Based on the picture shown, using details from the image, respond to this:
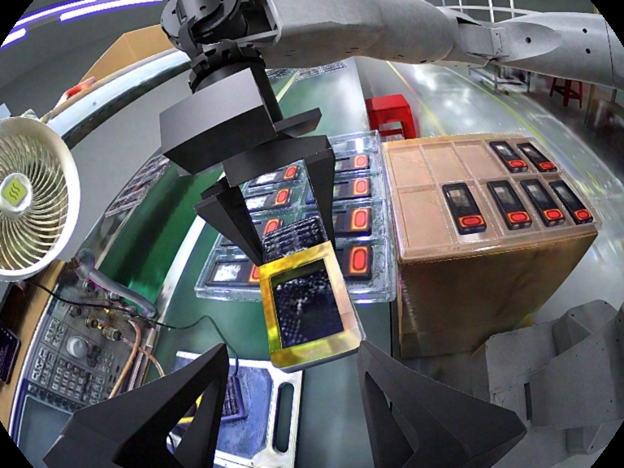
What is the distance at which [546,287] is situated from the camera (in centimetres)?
40.3

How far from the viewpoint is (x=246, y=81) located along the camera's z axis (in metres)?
0.080

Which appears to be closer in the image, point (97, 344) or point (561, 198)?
point (97, 344)

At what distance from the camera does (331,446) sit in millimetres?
205

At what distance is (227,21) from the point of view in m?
0.124

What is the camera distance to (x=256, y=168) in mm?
153

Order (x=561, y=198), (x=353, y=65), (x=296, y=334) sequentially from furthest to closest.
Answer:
(x=353, y=65) → (x=561, y=198) → (x=296, y=334)

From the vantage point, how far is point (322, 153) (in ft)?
0.497

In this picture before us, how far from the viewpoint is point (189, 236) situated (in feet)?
1.792

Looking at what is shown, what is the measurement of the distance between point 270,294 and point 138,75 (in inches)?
22.62

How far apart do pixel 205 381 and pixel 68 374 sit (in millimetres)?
359

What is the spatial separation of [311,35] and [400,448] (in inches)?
10.26

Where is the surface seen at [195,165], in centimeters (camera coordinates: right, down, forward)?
(-5.0, -2.9, 9.6)

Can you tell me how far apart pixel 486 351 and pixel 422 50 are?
2.644ft

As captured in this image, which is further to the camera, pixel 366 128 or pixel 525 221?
pixel 366 128

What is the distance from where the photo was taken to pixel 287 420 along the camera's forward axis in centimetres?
23.8

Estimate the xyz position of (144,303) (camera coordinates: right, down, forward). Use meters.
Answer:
(-0.272, 0.112, 0.332)
